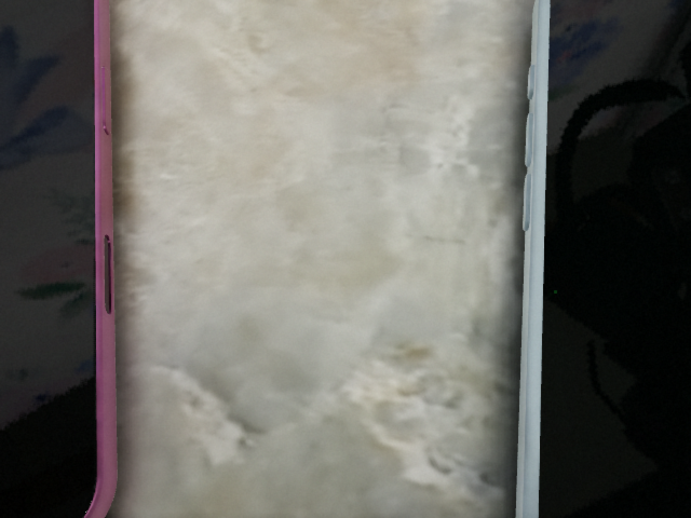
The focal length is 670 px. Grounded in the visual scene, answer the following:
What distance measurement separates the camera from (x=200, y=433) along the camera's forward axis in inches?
4.98

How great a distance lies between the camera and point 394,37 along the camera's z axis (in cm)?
15.9

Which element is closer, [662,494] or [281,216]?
[662,494]

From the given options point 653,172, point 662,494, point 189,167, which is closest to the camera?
point 662,494

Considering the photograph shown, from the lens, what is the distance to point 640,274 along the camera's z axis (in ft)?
0.391

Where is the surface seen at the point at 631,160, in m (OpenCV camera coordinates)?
(0.055, -0.019, 0.127)

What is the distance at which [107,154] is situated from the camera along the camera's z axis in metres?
0.145

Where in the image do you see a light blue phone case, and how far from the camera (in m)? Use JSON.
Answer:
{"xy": [538, 104], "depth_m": 0.133}

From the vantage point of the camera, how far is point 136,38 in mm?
165

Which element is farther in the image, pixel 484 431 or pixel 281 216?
pixel 281 216

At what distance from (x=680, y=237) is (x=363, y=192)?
0.062 meters

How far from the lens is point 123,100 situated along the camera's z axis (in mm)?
158

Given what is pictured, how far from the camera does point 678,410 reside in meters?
0.110

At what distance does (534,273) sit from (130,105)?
0.101 m

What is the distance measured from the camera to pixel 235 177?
14.8cm

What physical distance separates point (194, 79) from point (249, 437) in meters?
0.085

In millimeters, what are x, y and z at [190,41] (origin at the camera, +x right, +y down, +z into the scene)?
(-38, -53, 163)

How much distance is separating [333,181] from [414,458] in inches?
2.37
